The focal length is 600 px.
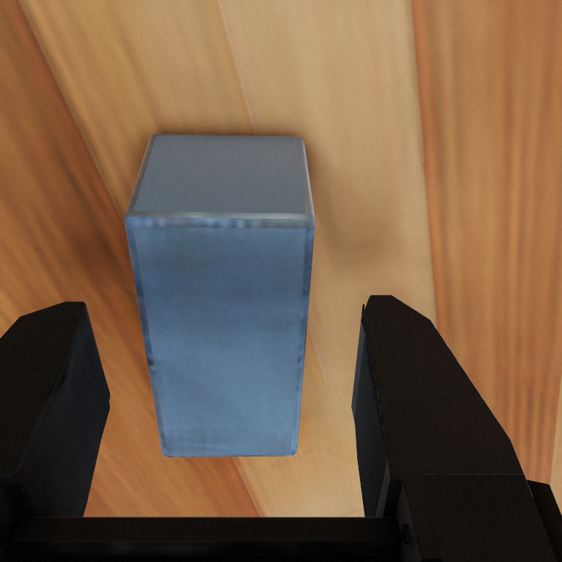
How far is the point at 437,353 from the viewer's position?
9.3 centimetres

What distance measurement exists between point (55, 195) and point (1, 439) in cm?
5.7

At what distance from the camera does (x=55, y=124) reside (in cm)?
11.0

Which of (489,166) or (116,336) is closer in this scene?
(489,166)

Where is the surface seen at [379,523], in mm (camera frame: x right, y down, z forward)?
(13, 31, 77)

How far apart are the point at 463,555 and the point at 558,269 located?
86 mm

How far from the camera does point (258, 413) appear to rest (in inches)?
4.60

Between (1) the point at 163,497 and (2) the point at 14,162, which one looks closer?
(2) the point at 14,162

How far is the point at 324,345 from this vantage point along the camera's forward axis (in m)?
0.147

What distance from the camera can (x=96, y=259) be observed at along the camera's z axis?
129mm

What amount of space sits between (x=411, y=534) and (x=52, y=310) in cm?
6.6

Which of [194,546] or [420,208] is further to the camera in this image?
[420,208]

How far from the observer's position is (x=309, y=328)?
143 millimetres

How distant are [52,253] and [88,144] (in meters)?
0.028

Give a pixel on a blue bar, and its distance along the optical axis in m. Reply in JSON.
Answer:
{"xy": [236, 236], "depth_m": 0.091}

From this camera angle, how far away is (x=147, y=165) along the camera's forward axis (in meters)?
0.100

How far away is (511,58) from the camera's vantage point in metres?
0.104

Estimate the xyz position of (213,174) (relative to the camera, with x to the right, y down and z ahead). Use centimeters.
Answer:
(-1.1, -1.8, 9.8)
